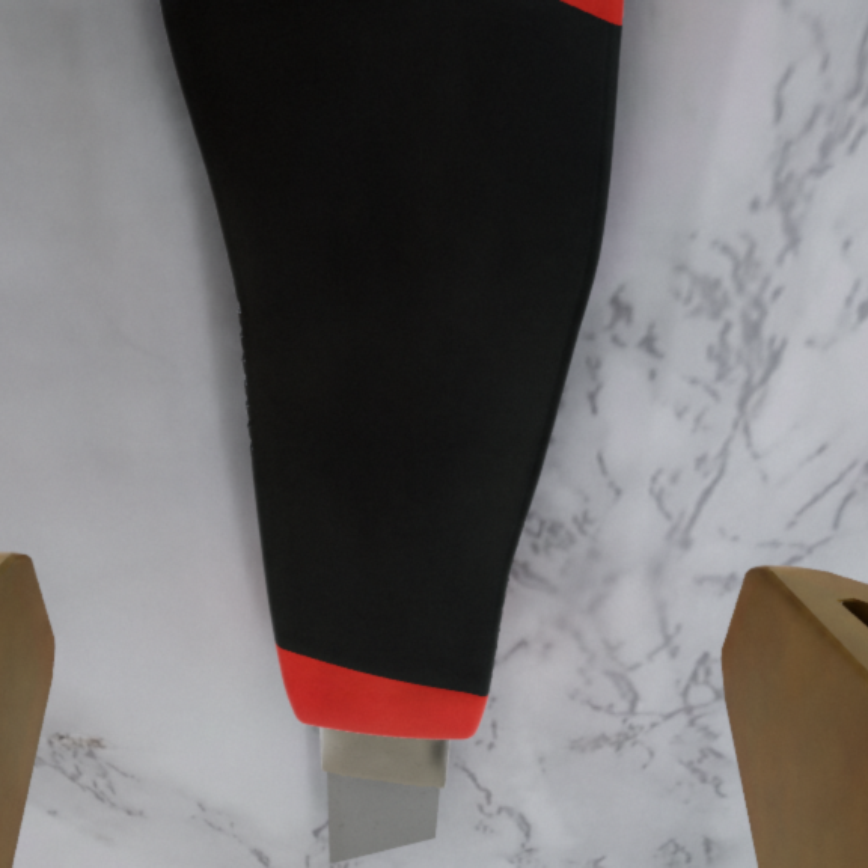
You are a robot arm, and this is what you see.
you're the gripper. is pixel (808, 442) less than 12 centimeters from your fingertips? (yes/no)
Yes
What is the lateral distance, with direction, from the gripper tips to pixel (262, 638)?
Left: 2.0 centimeters
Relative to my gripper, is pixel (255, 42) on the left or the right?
Left
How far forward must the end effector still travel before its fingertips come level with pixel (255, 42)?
~2.4 centimeters
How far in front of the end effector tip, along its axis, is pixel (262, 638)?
~4.4 centimeters
